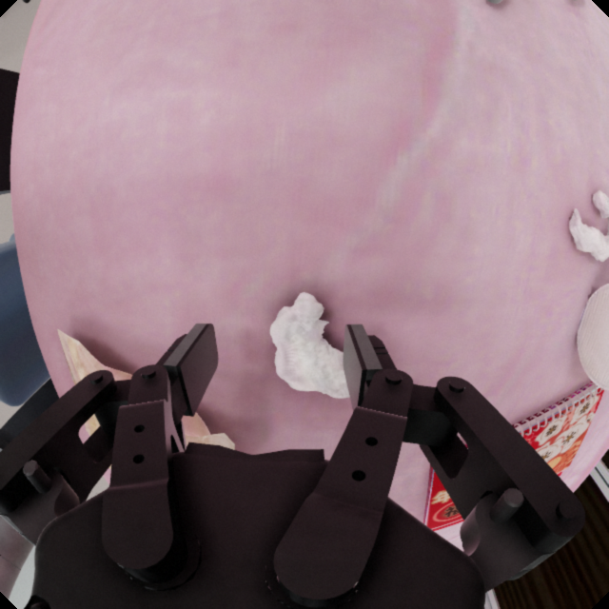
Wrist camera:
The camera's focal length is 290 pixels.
How far are the fingers' ends from the crumpled white scrap located at 295,351? That's about 1.6cm.
wrist camera vertical offset from the tool axis to the point at 542,434 Jog 11.6cm down.
Gripper needs to face the point at 585,315. What's the shift across and up/down? Roughly 22.6cm to the right and 0.1cm up.
By how much, and which way, is the point at 575,231 off to the side of the gripper? Maybe 18.4cm to the right.
How much up-down offset separates the point at 575,231 from the TCP's approach line in the tool frame? Jog 6.0cm up.
